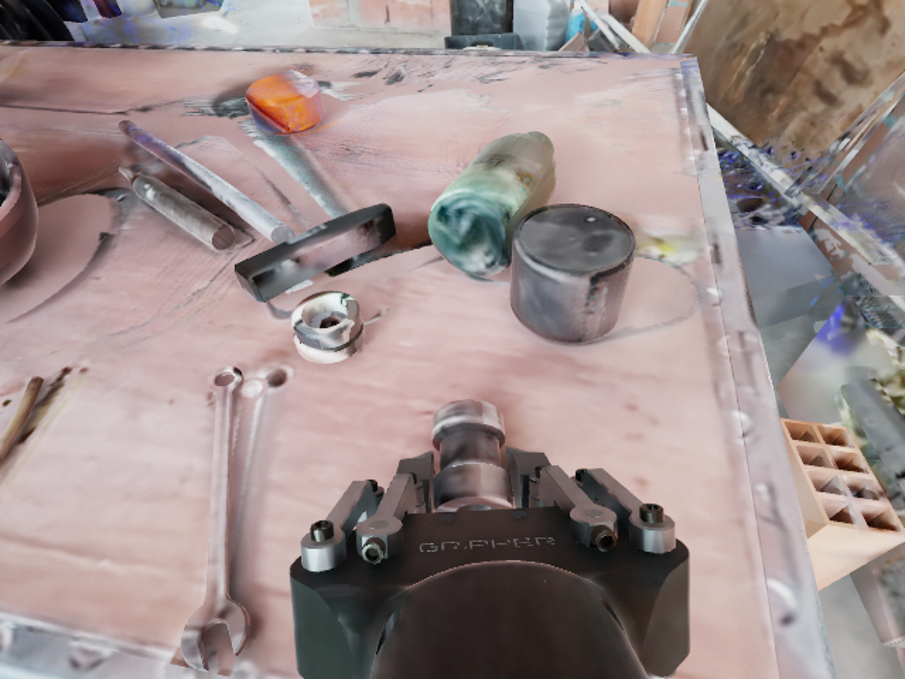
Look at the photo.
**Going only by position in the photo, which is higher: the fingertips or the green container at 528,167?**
The green container at 528,167 is higher in the photo.

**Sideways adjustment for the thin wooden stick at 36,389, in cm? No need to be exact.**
Something like 23 cm to the left.

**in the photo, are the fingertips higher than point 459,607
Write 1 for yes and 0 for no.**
1.

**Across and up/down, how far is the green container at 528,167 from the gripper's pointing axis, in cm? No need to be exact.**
Go 4 cm to the right and 16 cm up.

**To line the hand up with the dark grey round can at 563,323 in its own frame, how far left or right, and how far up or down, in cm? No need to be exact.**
To center the dark grey round can at 563,323 on the tool axis, the gripper moves 5 cm to the right and 6 cm up.

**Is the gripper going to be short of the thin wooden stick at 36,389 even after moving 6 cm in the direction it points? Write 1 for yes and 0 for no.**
0

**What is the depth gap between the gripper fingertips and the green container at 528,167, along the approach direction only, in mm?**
Looks like 97 mm.

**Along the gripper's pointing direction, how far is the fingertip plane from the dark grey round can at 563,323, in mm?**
Estimated 42 mm.

